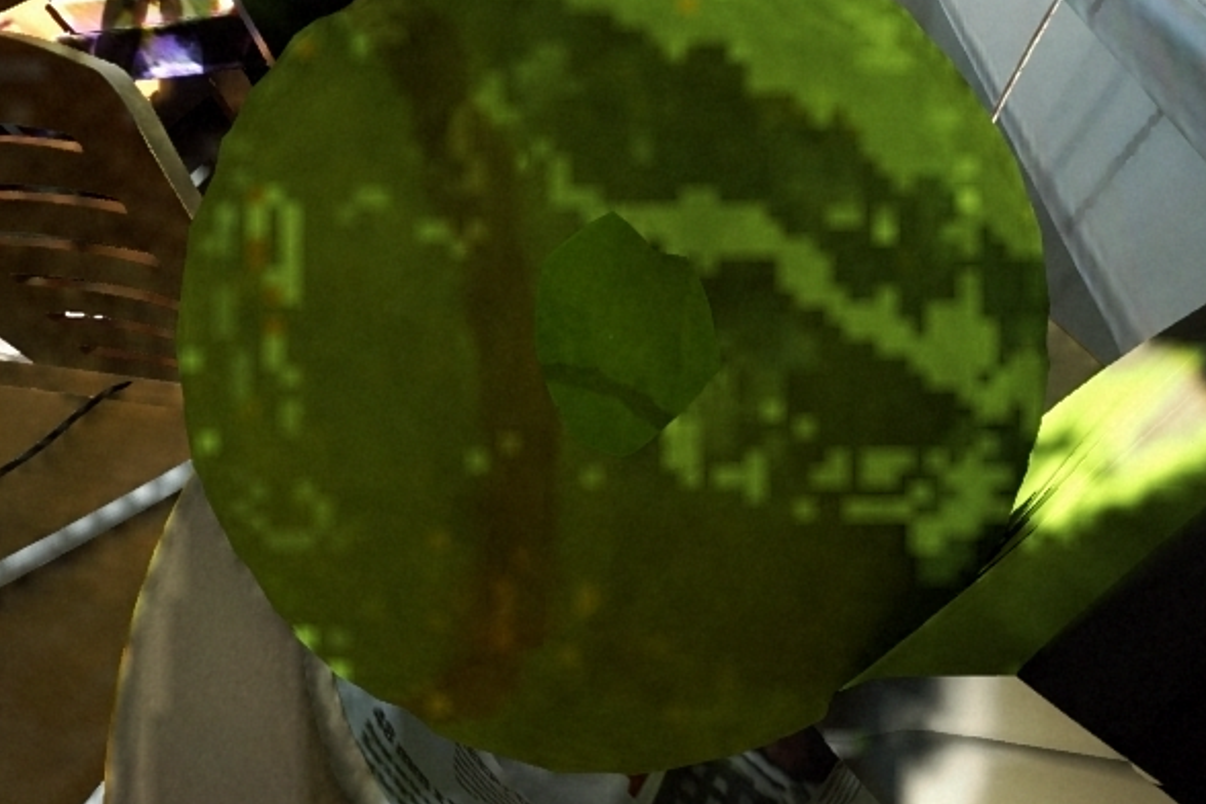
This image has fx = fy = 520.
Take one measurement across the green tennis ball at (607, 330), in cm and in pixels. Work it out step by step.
Actual size: about 3.9 cm
Endpoints: (289, 625), (927, 36)
Size in the image = sqrt((927 - 289)^2 + (625 - 36)^2) = 868 px
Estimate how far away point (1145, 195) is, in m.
0.191
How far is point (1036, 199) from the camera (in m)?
0.270
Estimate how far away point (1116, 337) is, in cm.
19.8
